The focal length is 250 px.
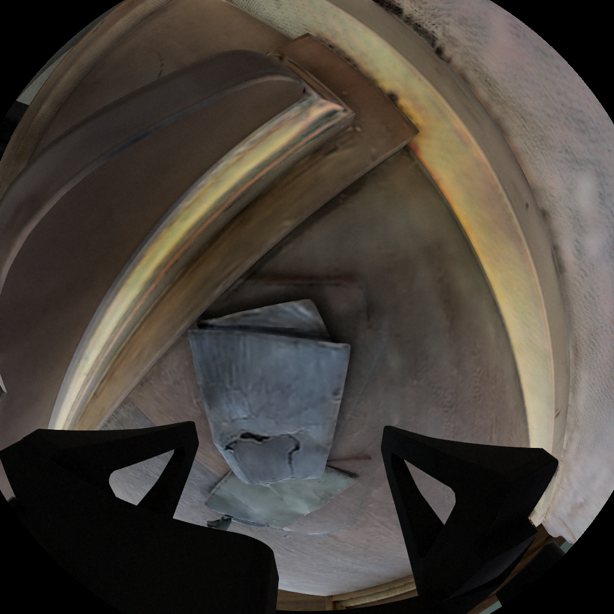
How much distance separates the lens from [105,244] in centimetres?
4.6

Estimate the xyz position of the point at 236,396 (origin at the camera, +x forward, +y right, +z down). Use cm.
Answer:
(11.1, -3.4, 4.3)

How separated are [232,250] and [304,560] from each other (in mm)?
343

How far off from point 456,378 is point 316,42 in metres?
0.183

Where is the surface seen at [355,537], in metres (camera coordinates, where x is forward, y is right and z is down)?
(0.166, 0.049, 0.230)

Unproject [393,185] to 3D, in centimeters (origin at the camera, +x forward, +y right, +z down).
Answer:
(9.5, 3.8, -5.3)

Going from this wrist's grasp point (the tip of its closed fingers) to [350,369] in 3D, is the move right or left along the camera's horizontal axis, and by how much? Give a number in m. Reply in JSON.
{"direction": "right", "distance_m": 0.030}

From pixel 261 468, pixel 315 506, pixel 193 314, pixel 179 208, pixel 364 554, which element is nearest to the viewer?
pixel 179 208

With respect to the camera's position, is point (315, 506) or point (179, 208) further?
point (315, 506)

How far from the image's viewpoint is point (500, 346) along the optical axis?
4.52 inches

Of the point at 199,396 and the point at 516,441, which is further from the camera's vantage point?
the point at 516,441

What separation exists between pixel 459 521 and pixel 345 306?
0.092m

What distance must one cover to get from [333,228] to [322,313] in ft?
0.122

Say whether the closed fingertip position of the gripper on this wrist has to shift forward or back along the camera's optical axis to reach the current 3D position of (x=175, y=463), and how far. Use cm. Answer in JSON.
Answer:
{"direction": "back", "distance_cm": 2.1}

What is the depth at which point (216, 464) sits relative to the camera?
133 millimetres

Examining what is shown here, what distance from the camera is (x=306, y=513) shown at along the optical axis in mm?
146

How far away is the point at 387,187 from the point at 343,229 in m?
0.028

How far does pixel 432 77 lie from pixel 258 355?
0.130 m

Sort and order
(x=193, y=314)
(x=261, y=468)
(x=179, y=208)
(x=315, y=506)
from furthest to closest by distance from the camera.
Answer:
(x=315, y=506) → (x=261, y=468) → (x=193, y=314) → (x=179, y=208)

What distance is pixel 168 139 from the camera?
0.035m

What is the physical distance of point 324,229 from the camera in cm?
10.0

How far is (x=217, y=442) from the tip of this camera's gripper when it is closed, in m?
0.047

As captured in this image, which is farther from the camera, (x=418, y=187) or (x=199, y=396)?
(x=199, y=396)

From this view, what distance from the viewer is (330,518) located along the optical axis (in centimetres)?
15.2

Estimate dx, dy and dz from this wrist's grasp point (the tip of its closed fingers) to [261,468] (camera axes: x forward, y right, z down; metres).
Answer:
(0.017, -0.017, 0.031)

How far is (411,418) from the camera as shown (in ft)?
0.408

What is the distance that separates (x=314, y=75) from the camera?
0.217 ft
